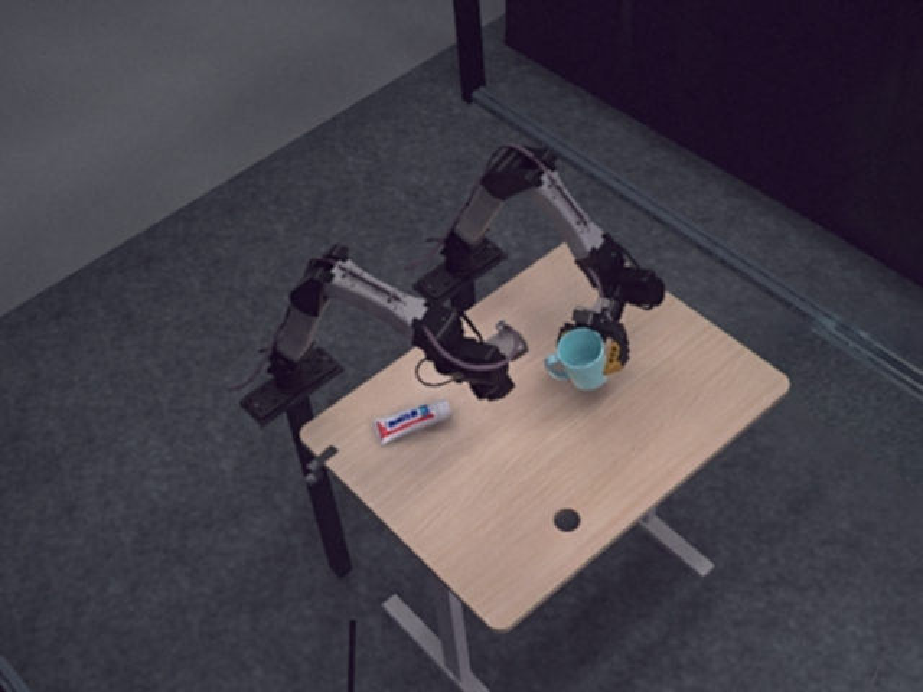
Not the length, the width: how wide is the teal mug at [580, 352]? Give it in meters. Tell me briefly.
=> 0.12 metres or so.
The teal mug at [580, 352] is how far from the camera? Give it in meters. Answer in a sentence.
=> It's 2.45 metres away.
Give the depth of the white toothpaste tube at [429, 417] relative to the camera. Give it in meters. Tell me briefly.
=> Approximately 2.46 metres.
